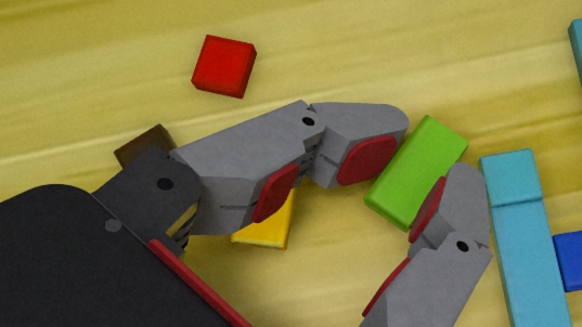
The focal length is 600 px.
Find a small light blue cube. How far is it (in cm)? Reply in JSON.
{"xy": [512, 179], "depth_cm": 31.7}
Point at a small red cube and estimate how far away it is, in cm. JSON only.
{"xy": [231, 61], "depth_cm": 33.9}
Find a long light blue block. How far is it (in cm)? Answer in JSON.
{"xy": [527, 293], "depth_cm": 30.3}
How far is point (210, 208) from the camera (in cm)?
24.2
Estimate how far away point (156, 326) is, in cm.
17.8
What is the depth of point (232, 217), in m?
0.250
